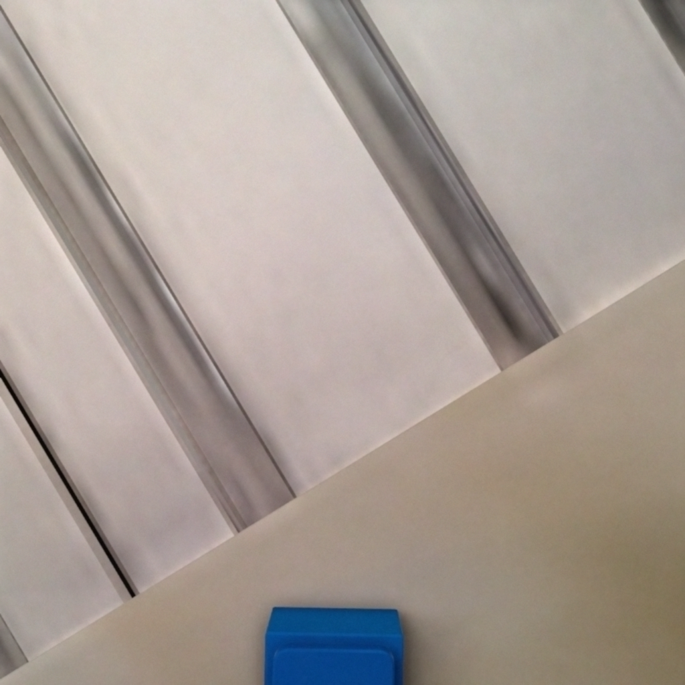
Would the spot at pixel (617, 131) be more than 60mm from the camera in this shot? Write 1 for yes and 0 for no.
1
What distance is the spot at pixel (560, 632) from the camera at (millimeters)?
103
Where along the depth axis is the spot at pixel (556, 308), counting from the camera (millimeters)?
105
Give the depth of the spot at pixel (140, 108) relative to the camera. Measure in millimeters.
105
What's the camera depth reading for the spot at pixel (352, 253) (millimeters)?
105
